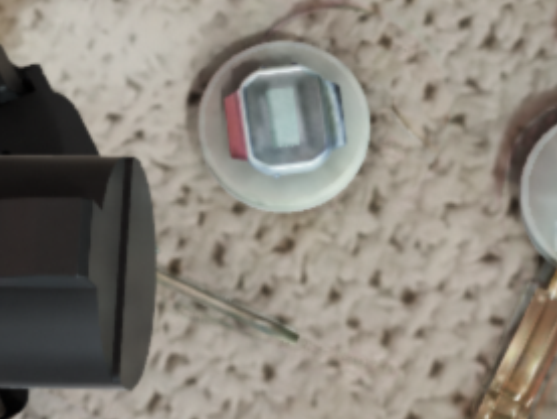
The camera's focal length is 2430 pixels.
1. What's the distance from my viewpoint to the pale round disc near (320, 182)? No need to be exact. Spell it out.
seventy-nine centimetres
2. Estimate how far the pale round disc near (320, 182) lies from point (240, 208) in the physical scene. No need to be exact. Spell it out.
three centimetres
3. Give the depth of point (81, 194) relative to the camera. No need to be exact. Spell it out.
fifty-seven centimetres
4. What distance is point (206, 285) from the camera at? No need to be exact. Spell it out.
seventy-nine centimetres
